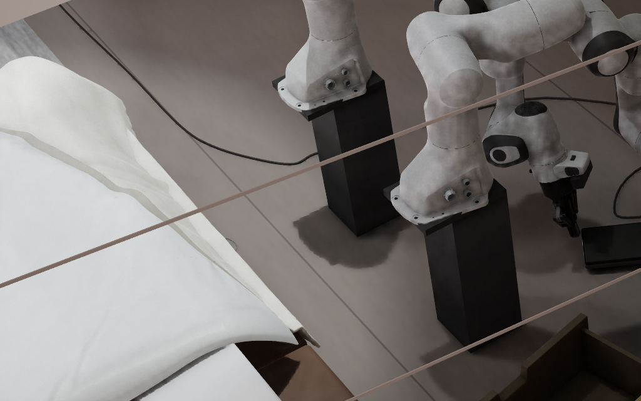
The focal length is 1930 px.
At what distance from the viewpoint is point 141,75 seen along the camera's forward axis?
5315 millimetres

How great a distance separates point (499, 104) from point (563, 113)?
0.53 m

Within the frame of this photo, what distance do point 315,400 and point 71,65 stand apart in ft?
5.84

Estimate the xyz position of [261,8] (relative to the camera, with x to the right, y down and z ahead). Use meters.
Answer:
(-0.166, -0.544, 5.471)

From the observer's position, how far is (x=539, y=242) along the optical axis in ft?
14.96

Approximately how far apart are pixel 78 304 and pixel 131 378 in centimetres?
23.4

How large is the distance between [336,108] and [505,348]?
2.191ft

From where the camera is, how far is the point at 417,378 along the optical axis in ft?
14.07

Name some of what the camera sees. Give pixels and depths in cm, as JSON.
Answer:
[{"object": "power brick", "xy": [627, 244], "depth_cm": 443.5}]

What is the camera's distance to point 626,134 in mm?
4270

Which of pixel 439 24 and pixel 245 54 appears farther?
pixel 245 54

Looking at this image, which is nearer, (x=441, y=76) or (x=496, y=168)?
(x=441, y=76)

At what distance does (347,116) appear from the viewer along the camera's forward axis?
14.592 feet

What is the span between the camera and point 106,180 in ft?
13.99

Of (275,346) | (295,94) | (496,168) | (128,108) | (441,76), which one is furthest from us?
(128,108)

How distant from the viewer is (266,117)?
200.24 inches

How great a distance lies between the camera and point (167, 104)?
17.042 ft

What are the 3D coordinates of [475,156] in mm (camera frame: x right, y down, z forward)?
(323, -92, 4016)
